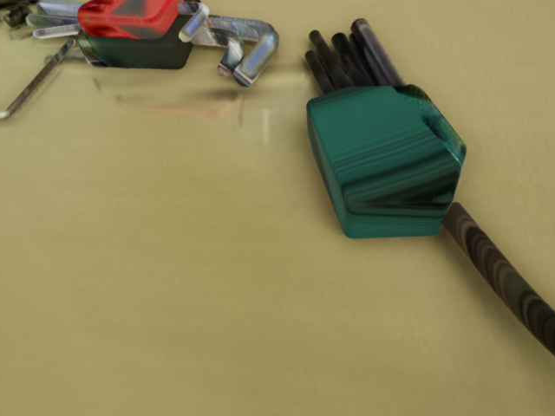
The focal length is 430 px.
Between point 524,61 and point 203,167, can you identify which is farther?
point 524,61

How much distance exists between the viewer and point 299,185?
19.3cm

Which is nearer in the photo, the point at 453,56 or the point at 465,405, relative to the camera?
the point at 465,405

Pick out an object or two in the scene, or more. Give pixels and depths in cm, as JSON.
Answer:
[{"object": "long hex key", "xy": [64, 48], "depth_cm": 26.6}]

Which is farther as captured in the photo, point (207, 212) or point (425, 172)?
point (207, 212)

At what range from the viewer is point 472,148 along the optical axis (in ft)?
0.645

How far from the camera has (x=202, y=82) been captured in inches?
9.47

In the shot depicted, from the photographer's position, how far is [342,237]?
0.578 feet

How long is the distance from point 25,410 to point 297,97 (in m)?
0.180

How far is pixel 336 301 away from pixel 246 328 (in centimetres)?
3.5

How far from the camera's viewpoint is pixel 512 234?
0.171m

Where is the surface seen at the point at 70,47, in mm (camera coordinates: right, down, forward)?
(-132, -103, 270)

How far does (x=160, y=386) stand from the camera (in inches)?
5.82

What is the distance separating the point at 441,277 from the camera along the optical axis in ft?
0.534

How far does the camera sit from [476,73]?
0.224 metres

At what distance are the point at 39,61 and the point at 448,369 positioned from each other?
0.283m

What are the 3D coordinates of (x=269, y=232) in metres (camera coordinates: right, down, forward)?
(-0.004, 0.010, 0.180)

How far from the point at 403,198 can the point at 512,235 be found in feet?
0.164
